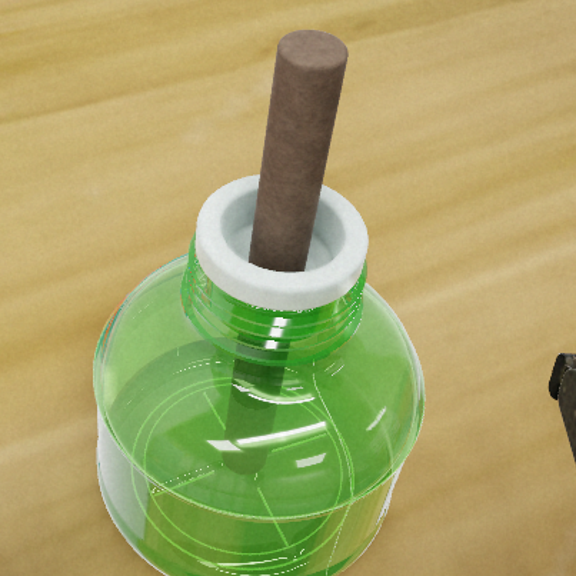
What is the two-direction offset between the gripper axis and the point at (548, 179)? Go 2.9 inches to the right and 0.7 inches down.
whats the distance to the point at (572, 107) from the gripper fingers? I'd put it at 5.8 inches.
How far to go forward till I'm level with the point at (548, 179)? 3.6 inches or so.
